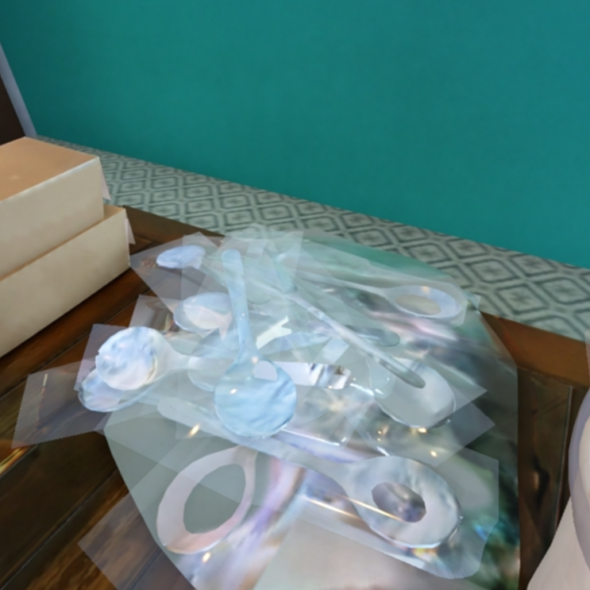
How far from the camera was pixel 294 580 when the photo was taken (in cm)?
17.2

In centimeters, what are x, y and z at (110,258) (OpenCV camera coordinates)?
(-15.3, -3.0, 35.2)

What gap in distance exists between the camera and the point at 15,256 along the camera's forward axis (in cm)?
28.3

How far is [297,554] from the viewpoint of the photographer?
0.588 feet

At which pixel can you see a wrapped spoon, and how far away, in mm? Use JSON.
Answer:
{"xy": [329, 329], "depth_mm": 250}

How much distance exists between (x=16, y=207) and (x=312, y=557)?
0.866ft

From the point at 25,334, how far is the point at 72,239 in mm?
76

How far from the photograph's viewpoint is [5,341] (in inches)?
11.52

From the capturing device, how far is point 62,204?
29.8cm

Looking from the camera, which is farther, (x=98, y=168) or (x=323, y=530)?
(x=98, y=168)

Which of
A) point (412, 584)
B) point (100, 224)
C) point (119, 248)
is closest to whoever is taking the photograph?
point (412, 584)

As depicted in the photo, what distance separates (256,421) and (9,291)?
0.635 ft

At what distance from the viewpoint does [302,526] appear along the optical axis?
18.8 centimetres

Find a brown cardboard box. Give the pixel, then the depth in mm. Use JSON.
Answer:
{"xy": [16, 316], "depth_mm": 293}

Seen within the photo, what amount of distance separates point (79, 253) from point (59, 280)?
2.5cm

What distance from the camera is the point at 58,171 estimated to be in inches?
11.47

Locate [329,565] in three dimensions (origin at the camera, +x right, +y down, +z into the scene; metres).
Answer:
(0.014, 0.112, 0.176)

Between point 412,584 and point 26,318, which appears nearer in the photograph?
point 412,584

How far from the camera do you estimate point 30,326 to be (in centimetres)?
30.7
